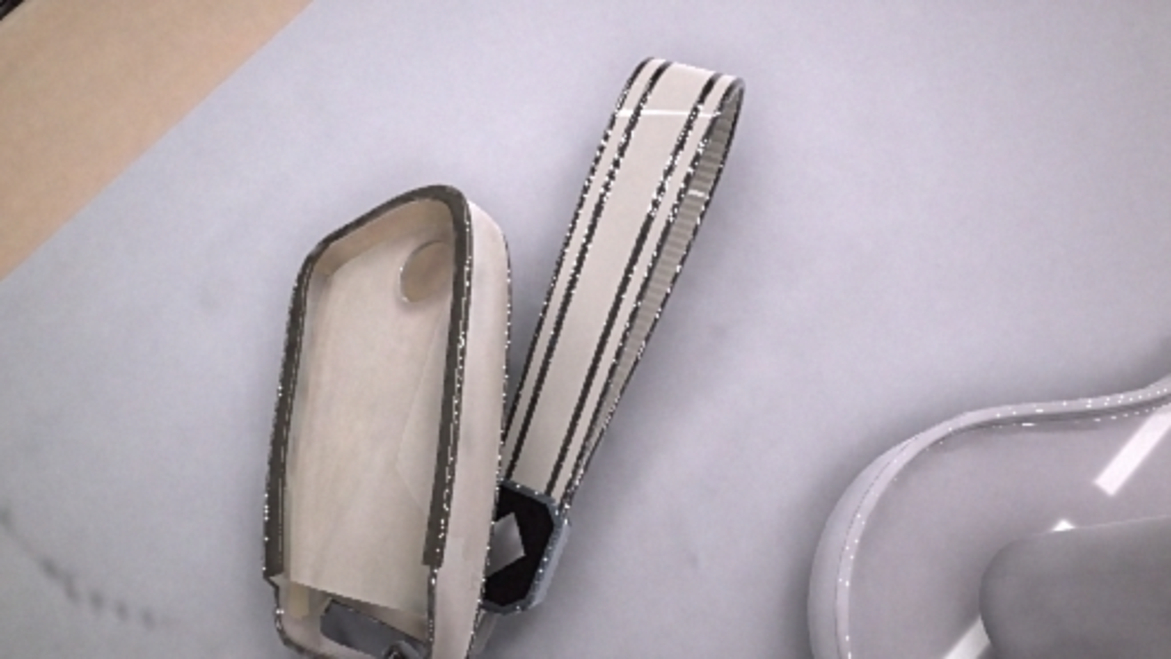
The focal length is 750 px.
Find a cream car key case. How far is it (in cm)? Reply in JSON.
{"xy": [431, 447], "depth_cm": 9.6}
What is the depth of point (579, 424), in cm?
10.7
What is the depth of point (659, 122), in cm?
11.0
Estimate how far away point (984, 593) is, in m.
0.096
